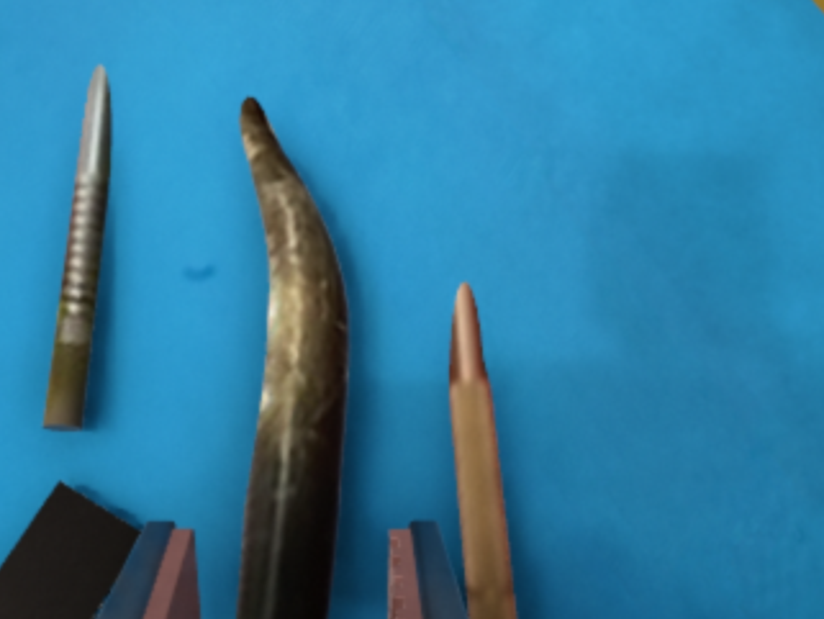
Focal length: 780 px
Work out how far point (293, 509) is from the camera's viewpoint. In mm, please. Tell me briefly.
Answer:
Looking through the camera, point (293, 509) is about 137 mm away.
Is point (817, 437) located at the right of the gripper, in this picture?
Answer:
Yes.
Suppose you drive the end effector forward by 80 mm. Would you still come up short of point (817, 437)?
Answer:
No.
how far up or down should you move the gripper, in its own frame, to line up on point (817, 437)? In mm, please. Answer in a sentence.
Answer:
In the eye-in-hand camera, the up/down gap between the gripper's aim and point (817, 437) is 5 mm up.
